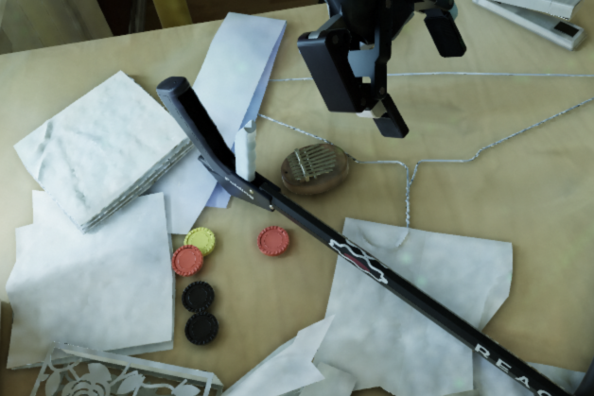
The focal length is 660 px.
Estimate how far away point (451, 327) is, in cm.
55.1
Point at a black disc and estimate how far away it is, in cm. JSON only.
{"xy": [209, 329], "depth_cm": 61.5}
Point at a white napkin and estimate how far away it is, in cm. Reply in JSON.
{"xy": [75, 293], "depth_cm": 64.2}
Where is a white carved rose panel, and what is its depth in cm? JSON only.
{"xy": [208, 379], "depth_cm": 55.3}
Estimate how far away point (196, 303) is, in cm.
63.2
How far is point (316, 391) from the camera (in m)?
0.553
